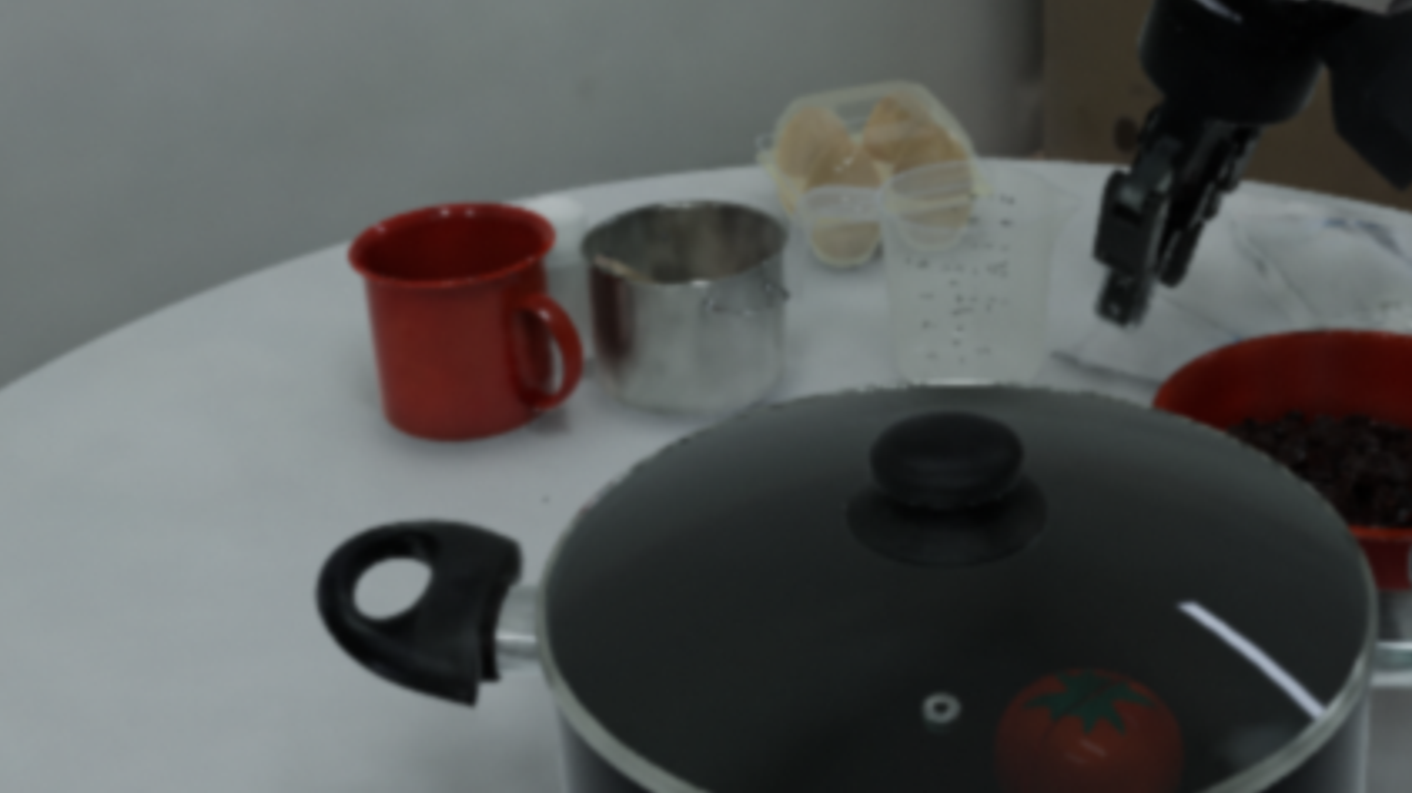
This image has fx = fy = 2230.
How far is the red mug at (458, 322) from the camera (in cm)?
102.0
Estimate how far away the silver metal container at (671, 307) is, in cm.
100.1
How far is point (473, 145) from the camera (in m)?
1.456
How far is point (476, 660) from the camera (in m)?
0.657
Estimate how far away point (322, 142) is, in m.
1.377
